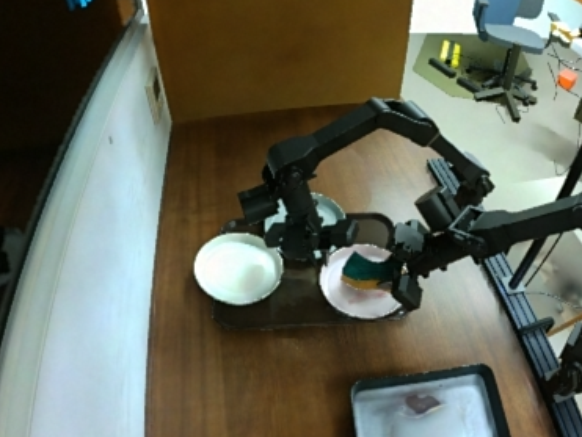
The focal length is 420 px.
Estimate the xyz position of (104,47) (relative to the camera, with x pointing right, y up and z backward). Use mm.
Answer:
(-394, 360, -771)

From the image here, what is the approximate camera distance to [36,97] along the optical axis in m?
0.480

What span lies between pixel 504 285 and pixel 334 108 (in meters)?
0.805

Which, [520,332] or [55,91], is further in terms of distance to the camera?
[520,332]

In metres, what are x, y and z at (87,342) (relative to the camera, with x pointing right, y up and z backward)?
(-0.270, -0.167, -0.495)

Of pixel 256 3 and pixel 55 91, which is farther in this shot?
pixel 256 3

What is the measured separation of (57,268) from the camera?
0.450 metres

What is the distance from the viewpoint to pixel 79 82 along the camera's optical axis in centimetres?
63.5

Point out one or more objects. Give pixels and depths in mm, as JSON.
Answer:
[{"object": "black rectangular tray", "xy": [466, 434], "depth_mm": 615}, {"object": "cream-white plate", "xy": [242, 259], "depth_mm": 902}]

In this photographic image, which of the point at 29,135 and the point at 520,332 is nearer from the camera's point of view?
the point at 29,135

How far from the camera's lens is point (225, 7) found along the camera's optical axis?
41.75 inches

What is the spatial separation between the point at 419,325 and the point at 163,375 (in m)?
0.505

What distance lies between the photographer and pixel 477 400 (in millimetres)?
658

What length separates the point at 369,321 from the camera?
781 mm

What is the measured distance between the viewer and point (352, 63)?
1.256 m

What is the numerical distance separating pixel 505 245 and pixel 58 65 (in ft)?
2.436

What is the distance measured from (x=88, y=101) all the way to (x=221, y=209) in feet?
1.463

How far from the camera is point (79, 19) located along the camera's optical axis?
2.058ft
